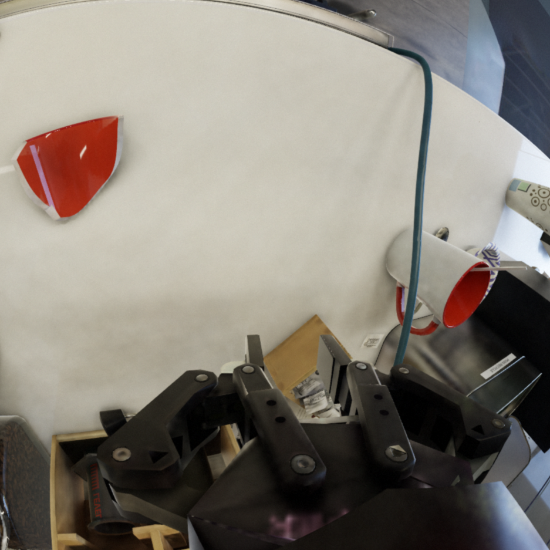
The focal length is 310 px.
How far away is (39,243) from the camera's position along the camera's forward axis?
212 mm

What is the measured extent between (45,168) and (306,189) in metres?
0.23

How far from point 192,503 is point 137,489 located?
16 mm

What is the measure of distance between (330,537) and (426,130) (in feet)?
1.03

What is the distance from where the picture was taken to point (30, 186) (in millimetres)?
167

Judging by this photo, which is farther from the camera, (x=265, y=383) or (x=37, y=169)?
(x=37, y=169)

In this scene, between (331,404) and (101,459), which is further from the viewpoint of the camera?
(331,404)

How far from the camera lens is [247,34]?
20.4 cm

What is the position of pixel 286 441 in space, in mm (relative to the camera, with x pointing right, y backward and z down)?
(3, -71, 42)

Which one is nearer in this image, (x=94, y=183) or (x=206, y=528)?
(x=206, y=528)

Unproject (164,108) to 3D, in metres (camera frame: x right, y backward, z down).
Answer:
(-0.084, -0.211, -0.134)

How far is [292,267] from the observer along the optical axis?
0.33 m

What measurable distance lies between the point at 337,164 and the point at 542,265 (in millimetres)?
843

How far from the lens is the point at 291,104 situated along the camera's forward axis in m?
0.25

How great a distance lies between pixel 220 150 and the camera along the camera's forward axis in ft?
0.81

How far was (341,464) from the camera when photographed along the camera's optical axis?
71mm

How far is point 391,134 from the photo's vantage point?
11.89 inches
